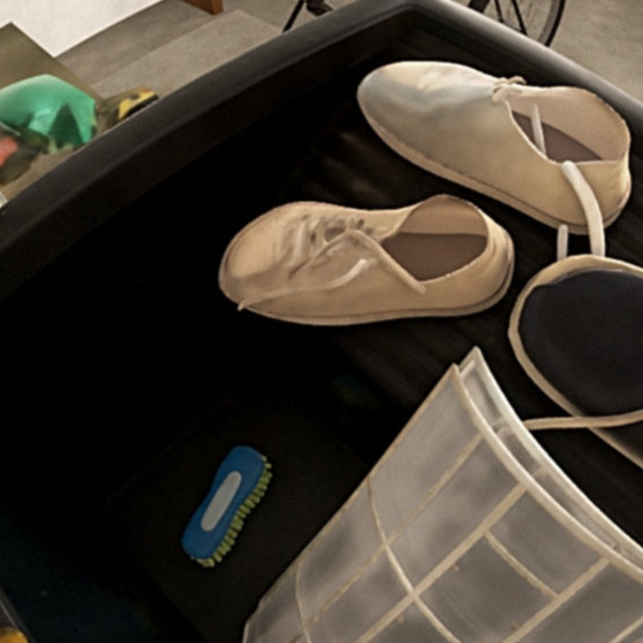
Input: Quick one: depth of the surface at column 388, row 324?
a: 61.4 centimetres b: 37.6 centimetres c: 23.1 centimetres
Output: b
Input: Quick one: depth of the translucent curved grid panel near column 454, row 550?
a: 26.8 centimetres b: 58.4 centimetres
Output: a
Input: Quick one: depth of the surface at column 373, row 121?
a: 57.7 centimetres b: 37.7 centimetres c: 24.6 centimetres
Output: b
